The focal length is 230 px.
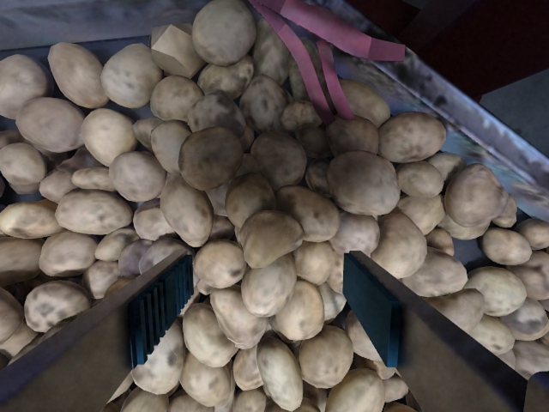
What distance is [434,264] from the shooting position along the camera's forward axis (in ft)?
0.645

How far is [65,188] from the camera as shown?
0.685ft

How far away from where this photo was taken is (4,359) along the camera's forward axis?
0.600 feet

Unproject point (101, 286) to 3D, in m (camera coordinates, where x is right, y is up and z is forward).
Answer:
(-0.160, -0.074, 0.212)

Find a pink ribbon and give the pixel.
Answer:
[328, 21]

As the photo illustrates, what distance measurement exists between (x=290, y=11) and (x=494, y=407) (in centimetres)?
19.0

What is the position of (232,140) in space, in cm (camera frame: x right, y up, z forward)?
(-3.0, 4.7, 16.4)

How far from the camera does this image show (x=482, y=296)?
193 millimetres

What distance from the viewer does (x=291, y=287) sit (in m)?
0.180

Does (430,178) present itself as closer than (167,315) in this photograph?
No

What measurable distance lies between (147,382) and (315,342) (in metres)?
0.144

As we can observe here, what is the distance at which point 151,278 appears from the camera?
82mm

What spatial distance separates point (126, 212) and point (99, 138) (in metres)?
0.070

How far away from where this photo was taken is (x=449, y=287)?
19.4cm

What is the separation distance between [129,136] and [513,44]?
17.07 inches

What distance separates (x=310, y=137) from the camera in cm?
21.3

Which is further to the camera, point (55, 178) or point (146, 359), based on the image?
point (55, 178)

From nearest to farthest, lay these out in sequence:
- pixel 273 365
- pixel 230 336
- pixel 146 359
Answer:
1. pixel 146 359
2. pixel 230 336
3. pixel 273 365

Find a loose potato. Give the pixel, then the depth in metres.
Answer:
(266,245), 0.149 metres
